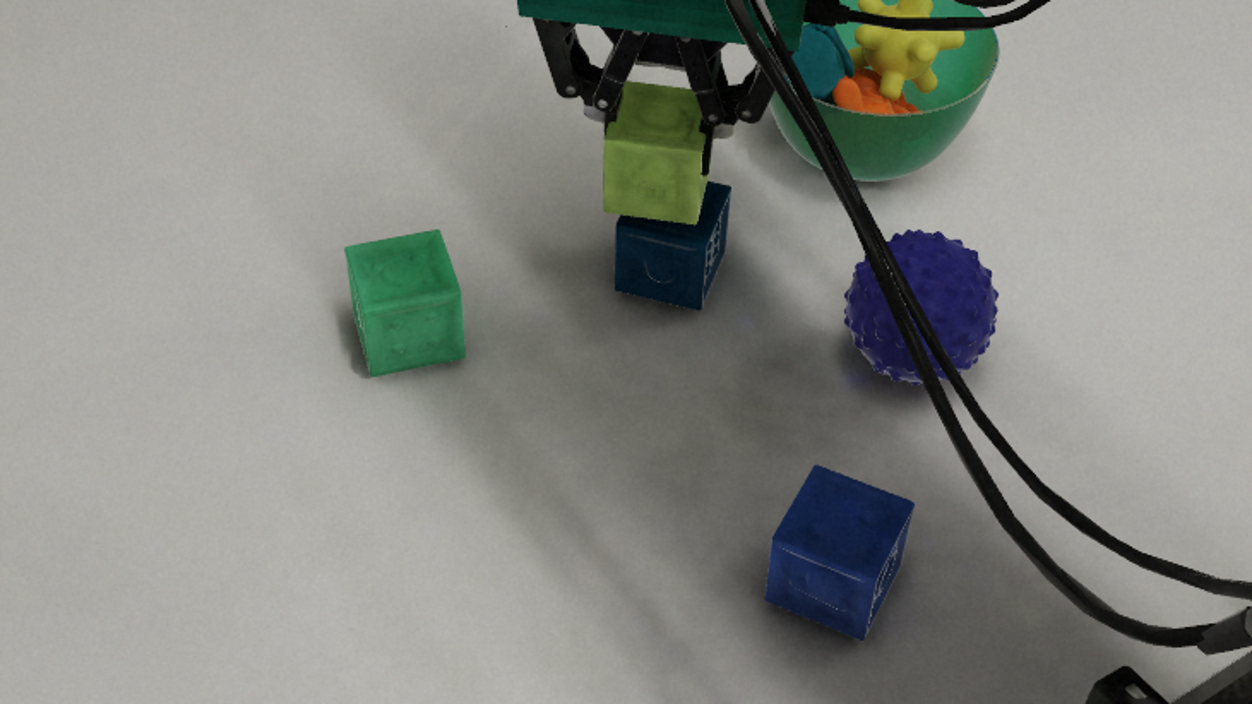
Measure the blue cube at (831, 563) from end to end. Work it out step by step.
Physical span ≈ 7.4 cm
Edges: (808, 619), (865, 483)
Span in pixels = √((865 - 808)² + (619 - 483)²) = 147 px
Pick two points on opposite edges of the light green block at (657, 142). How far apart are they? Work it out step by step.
Physical span ≈ 7.5 cm
Edges: (648, 219), (665, 85)
Span in pixels = √((665 - 648)² + (219 - 85)²) = 135 px
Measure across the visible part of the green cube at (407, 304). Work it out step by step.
Physical span ≈ 7.5 cm
Edges: (394, 236), (420, 368)
Span in pixels = √((420 - 394)² + (368 - 236)²) = 135 px
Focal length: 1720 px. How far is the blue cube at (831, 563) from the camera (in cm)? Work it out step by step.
Depth = focal length × physical span / span in pixels = 1720 × 7.4 / 147 = 86.6 cm
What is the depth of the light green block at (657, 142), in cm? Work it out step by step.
Depth = focal length × physical span / span in pixels = 1720 × 7.5 / 135 = 95.6 cm
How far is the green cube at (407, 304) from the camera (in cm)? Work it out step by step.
Depth = focal length × physical span / span in pixels = 1720 × 7.5 / 135 = 95.6 cm
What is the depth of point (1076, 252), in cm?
105.1
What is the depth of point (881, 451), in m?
0.937
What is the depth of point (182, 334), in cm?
98.0
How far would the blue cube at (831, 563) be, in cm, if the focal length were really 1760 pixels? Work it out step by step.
Depth = focal length × physical span / span in pixels = 1760 × 7.4 / 147 = 88.6 cm
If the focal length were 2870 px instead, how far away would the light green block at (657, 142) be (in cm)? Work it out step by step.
Depth = focal length × physical span / span in pixels = 2870 × 7.5 / 135 = 159.4 cm
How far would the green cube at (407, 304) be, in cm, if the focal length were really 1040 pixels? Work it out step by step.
Depth = focal length × physical span / span in pixels = 1040 × 7.5 / 135 = 57.8 cm
